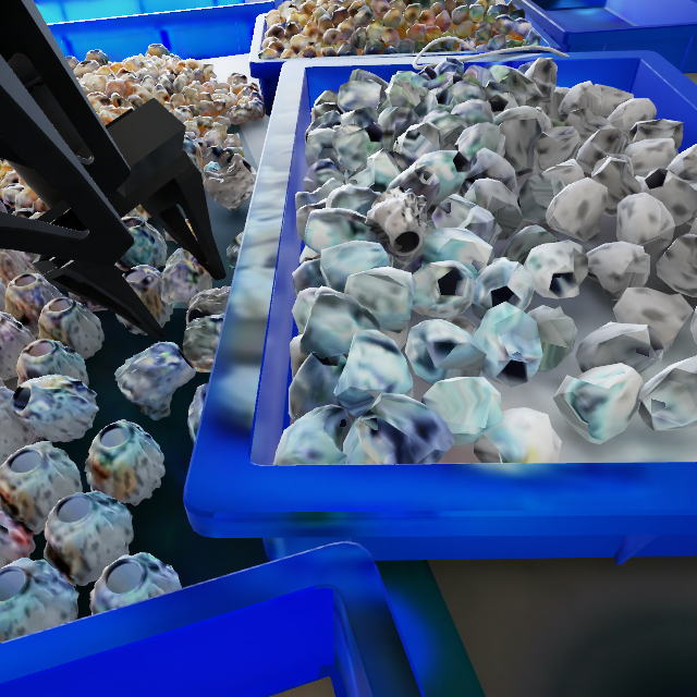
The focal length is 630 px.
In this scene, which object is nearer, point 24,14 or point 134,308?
point 24,14

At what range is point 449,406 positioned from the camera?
28.2cm

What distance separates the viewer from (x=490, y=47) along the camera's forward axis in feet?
2.343

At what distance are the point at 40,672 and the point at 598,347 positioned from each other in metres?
0.291

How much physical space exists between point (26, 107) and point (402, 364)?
18.1 centimetres

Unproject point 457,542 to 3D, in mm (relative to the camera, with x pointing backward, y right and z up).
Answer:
(-298, 52, -93)

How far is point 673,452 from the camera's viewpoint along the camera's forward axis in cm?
32.0

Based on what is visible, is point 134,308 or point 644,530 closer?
point 644,530

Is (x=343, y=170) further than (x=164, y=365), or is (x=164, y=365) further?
(x=343, y=170)

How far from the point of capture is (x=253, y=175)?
1.814 feet

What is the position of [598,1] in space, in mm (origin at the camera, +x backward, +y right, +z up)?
(-1056, 422, 586)

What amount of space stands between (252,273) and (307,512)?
169 millimetres

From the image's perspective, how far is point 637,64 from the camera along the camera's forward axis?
649 millimetres

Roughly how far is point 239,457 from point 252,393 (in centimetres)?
3.8

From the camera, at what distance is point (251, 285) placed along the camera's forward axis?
357 mm

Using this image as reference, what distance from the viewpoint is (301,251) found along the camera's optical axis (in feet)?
1.689

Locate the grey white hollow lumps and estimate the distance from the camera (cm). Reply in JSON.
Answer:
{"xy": [484, 129], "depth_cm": 46.4}

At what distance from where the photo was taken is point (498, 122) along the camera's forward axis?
495mm
